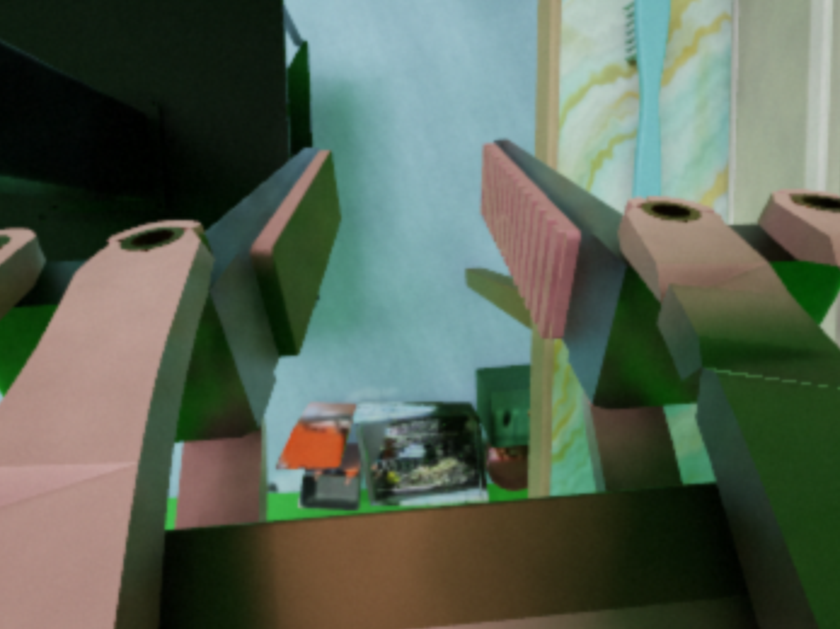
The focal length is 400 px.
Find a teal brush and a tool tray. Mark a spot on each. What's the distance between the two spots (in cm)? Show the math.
Teal brush: pixel (647, 158), depth ≈ 19.5 cm
Tool tray: pixel (410, 453), depth ≈ 91.8 cm
Difference in the image plane ≈ 50.8 cm
Depth difference = 91.8 − 19.5 = 72.3 cm
Distance = √(difference in the image plane² + depth difference²) = √(50.8² + 72.3²) = 88.4 cm
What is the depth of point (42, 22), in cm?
62.2
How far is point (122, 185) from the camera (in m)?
0.57
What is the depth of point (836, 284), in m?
0.05
